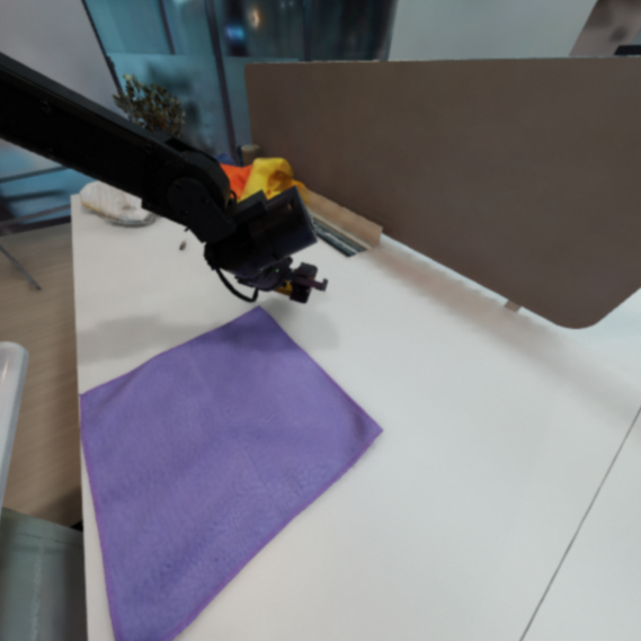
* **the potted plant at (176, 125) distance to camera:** 30.5 inches
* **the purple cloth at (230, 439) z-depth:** 11.8 inches
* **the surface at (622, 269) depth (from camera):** 14.5 inches
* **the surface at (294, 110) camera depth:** 29.2 inches
